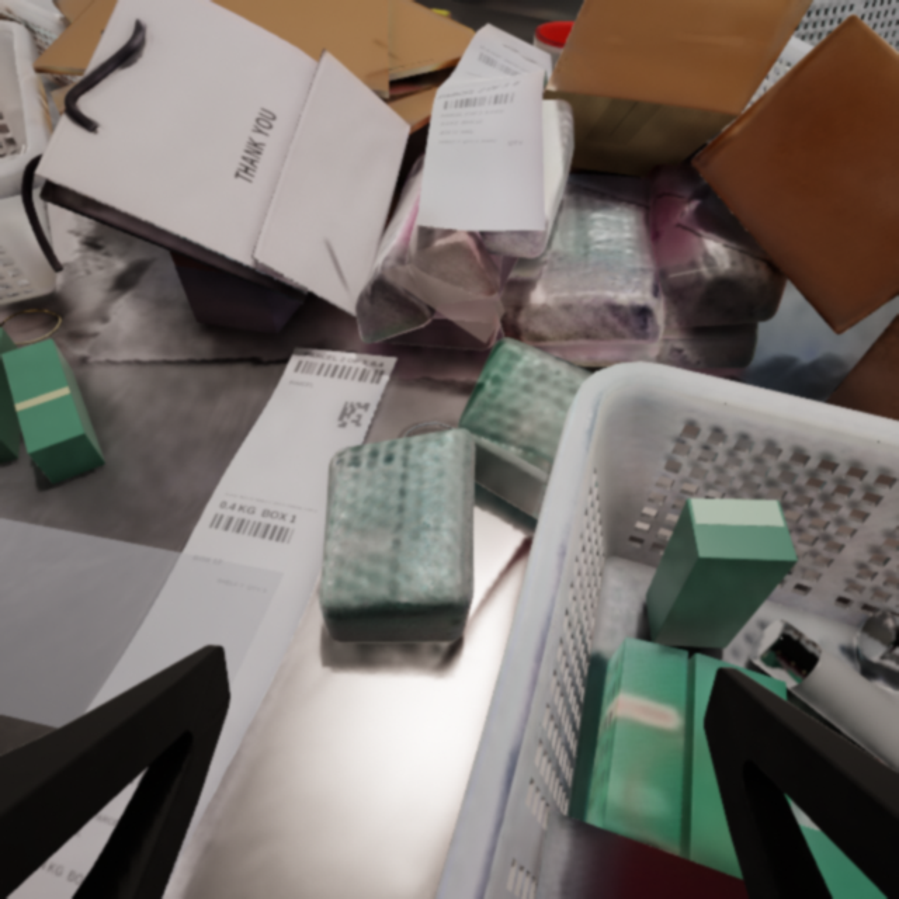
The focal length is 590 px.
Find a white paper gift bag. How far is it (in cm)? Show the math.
Location: (232, 111)
Endpoints: (198, 269), (237, 14)
Apparent size = √((237 - 198)² + (269 - 14)²) = 258 px
Physical size ≈ 17.7 cm
Depth = focal length × physical size / apparent size = 590 × 17.7 / 258 = 40.5 cm
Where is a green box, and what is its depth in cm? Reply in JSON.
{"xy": [705, 587], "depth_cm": 25.0}
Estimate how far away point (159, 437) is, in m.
0.39
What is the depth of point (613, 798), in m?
0.23
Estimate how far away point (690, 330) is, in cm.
42.3
